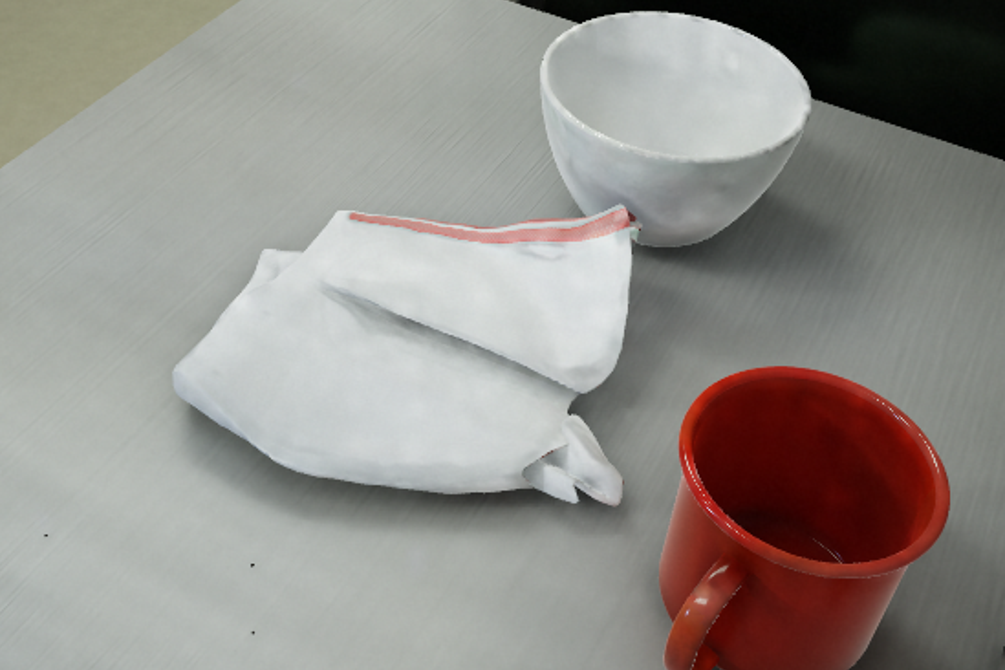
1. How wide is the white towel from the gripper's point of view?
172 millimeters
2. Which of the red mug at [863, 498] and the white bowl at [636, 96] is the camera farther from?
the white bowl
